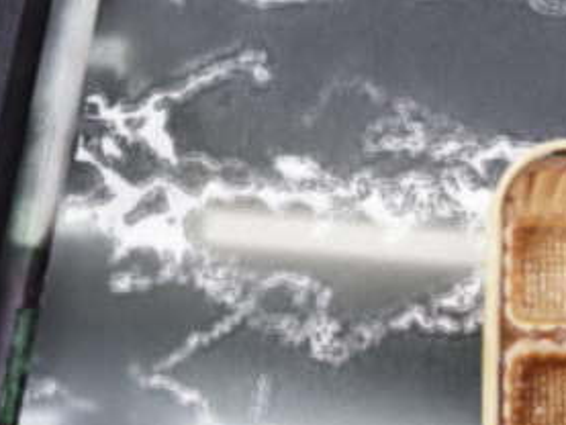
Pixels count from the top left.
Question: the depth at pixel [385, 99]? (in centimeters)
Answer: 20.0 cm, roughly.

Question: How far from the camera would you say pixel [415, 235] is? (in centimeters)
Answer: Its depth is about 18.3 cm.

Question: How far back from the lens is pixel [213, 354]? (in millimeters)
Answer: 197 mm or so.

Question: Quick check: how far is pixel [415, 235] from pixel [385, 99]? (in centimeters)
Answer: Estimated: 5.2 cm.

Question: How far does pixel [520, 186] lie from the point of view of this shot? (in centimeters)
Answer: The depth is 13.0 cm.

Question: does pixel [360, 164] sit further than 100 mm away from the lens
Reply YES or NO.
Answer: YES

